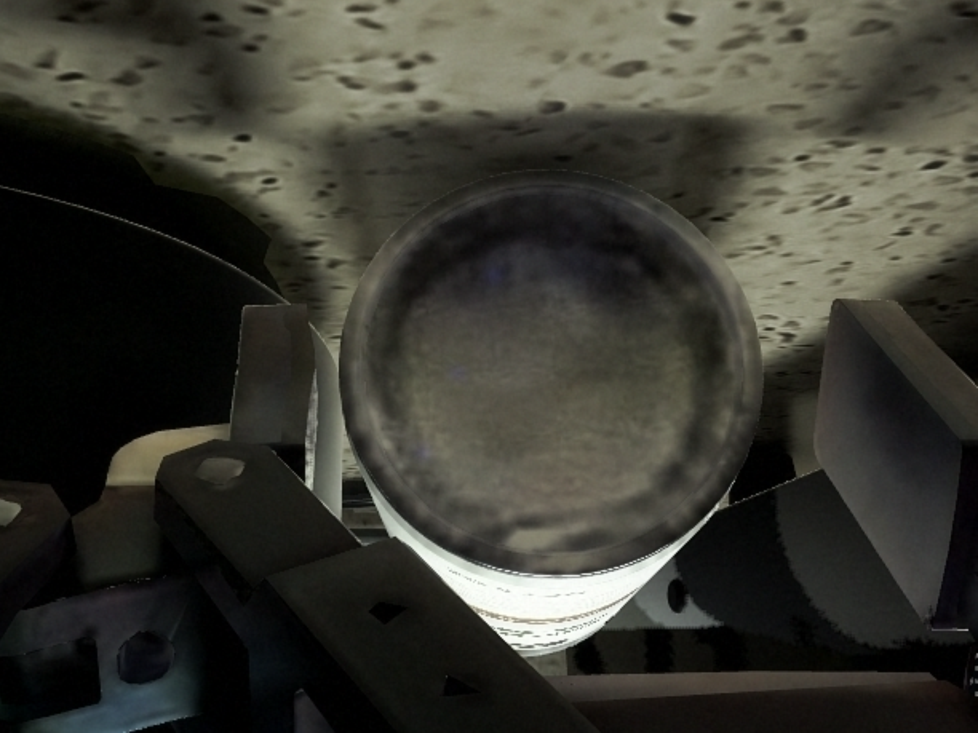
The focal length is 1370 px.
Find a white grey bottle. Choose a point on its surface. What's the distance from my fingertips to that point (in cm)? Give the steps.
Where the fingertips would meet: at (555, 355), depth ≈ 17.1 cm
White grey bottle: at (580, 401), depth ≈ 17.5 cm
Forward = object depth − fingertip depth = 17.5 − 17.1 = 0.4 cm
Right of the fingertips ≈ 0.4 cm
Down from the fingertips ≈ 0.6 cm
Straight-line distance = √(forward² + right² + down²) = √(0.4² + 0.4² + 0.6²) = 0.8 cm
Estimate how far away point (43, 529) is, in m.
0.110
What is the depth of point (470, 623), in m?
0.092
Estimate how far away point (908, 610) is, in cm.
21.4
